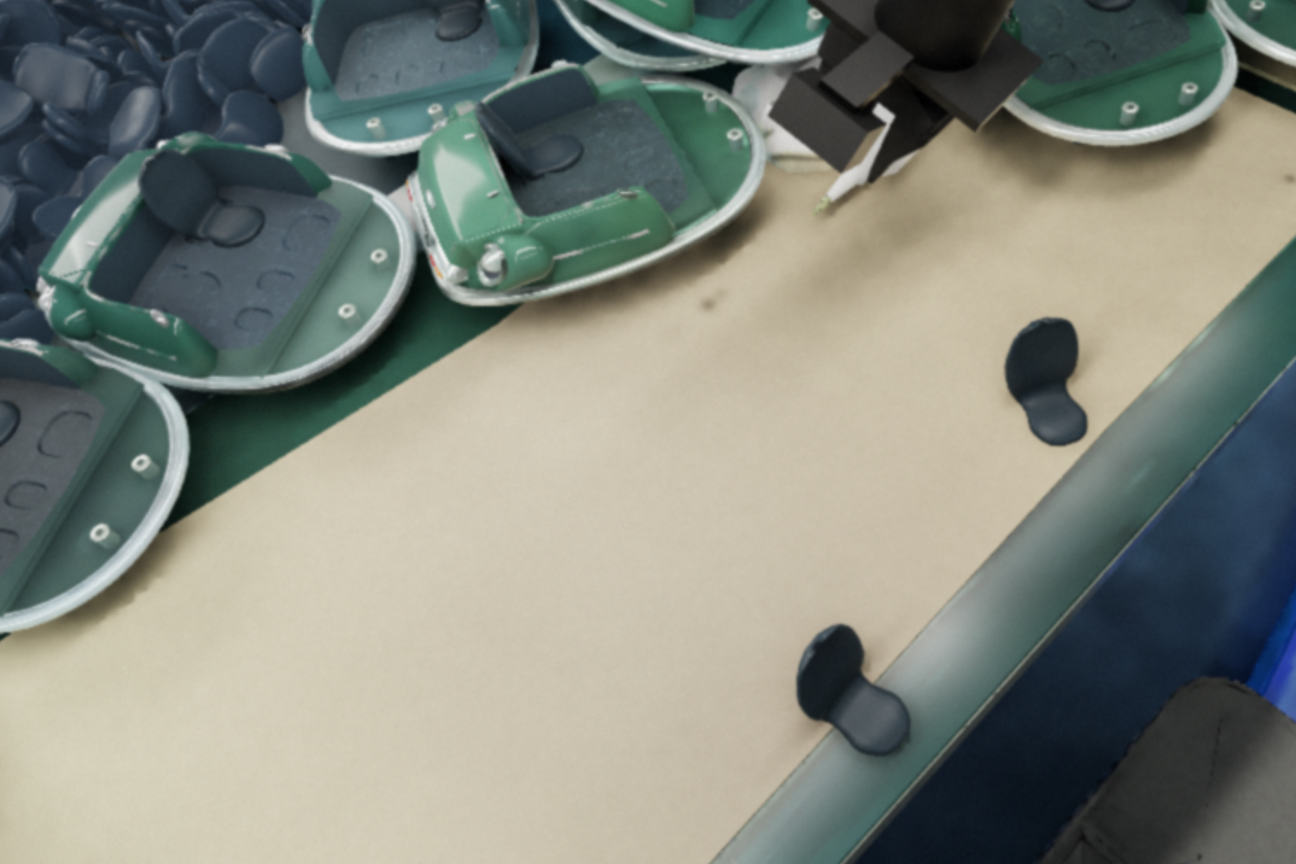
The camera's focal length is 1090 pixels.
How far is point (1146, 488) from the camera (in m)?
0.517
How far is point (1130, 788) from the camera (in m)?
0.884
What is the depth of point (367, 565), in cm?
51.9
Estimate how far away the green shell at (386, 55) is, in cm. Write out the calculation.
Actual span ≈ 14.6 cm
Edge pixels: (305, 79), (536, 12)
Span in pixels = √((536 − 305)² + (79 − 12)²) = 241 px
Distance = focal length × actual span / span in pixels = 1090 × 14.6 / 241 = 66.0 cm
